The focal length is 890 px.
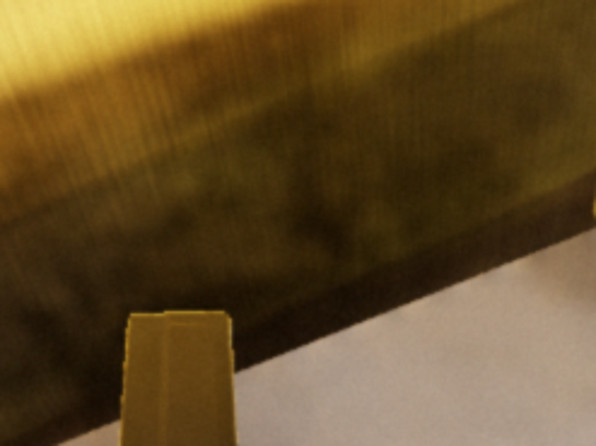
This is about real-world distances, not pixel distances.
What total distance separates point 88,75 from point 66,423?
156 millimetres

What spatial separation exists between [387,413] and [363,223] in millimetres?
204

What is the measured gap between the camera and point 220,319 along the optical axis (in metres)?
0.105

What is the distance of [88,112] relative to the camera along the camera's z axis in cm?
26.2

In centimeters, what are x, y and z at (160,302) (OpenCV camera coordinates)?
(-5.1, 3.0, 32.7)

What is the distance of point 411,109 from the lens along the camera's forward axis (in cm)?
32.6

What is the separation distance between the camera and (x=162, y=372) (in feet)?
0.317

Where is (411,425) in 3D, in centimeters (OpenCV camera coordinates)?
(1.8, 3.4, 14.9)

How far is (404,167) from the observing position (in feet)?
1.127

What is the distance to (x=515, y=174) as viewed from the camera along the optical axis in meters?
0.378

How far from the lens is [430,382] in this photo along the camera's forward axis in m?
0.155

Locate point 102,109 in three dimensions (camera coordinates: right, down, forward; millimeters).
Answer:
(-59, -34, 264)

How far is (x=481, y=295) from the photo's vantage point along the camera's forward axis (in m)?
0.169

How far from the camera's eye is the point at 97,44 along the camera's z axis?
0.250 meters
